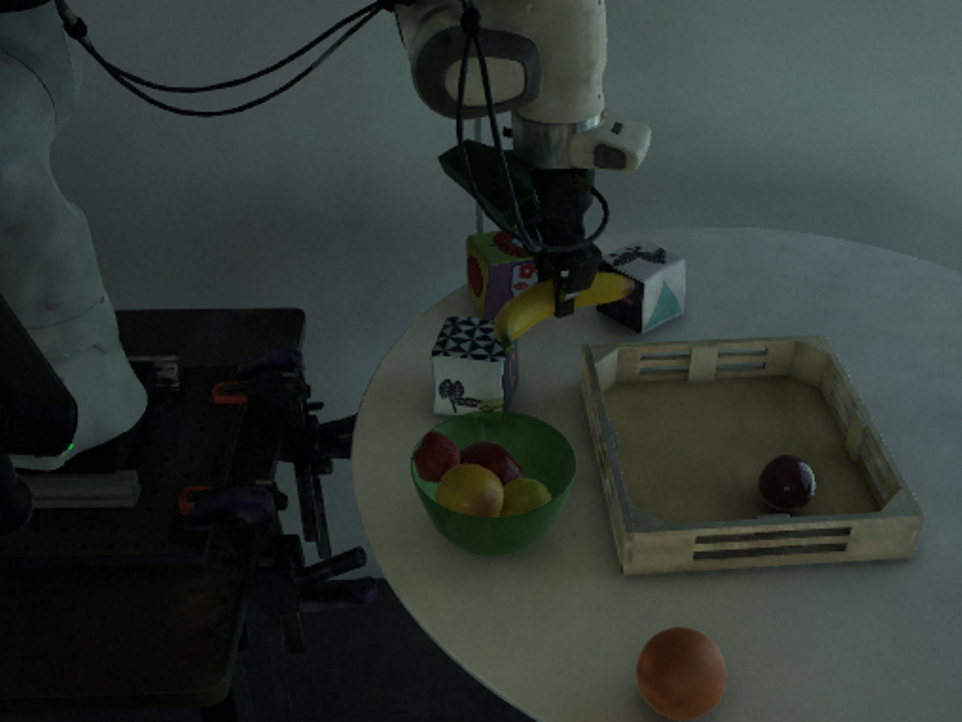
Give me the width of the dark purple fruit at x=783, y=482, please.
Answer:
About 5.4 cm
How wide does the orange fruit at x=663, y=677 measure?
Answer:
About 7.1 cm
Distance from the dark purple fruit at x=783, y=482 to the yellow orange fruit at x=466, y=489?
Answer:
About 31.7 cm
I'd like to know which is nearer the camera: the orange fruit at x=663, y=677 or the dark purple fruit at x=783, y=482.
Answer:
The orange fruit
i need the depth for the wooden box at x=714, y=425
Answer:
About 120.6 cm
